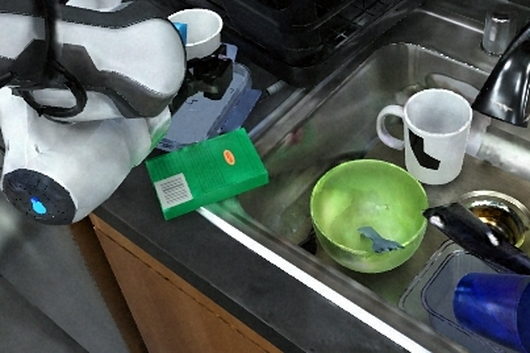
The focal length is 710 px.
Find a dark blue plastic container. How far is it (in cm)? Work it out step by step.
Position in the image: (499, 298)
Edges: (506, 347), (510, 274)
Span in the image = √((510 − 506)² + (347 − 274)²) = 73 px
Physical span ≈ 7.2 cm
Distance from the camera = focal length × physical span ÷ span in the image = 710 × 7.2 ÷ 73 = 70.0 cm
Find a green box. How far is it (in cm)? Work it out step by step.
Position in the image: (193, 175)
Edges: (155, 190), (257, 153)
Span in the image = √((257 − 155)² + (190 − 153)²) = 109 px
Physical span ≈ 12.6 cm
Distance from the camera = focal length × physical span ÷ span in the image = 710 × 12.6 ÷ 109 = 82.1 cm
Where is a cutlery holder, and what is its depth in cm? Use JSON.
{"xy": [249, 11], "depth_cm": 89.1}
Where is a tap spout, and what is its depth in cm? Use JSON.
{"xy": [504, 94], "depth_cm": 66.7}
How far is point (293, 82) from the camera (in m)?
0.93
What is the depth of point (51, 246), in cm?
111.9
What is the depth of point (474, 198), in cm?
96.6
